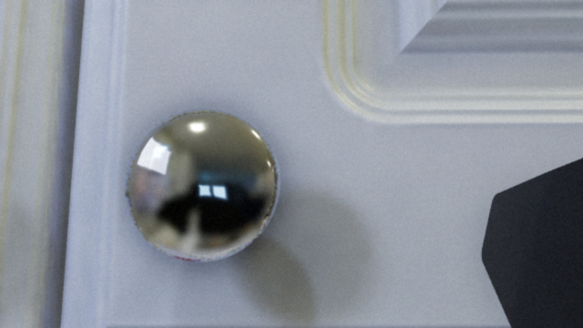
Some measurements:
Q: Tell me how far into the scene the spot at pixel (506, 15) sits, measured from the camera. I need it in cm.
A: The depth is 13.9 cm.
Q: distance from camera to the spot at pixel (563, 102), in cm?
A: Roughly 13.7 cm from the viewpoint.
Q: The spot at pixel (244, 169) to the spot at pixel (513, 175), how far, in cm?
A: Approximately 6.3 cm.
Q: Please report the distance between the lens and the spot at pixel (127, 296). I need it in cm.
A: 12.7 cm from the camera.
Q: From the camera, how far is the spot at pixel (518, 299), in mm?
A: Somewhere near 73 mm.
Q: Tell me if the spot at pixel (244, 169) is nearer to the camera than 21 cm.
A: Yes.
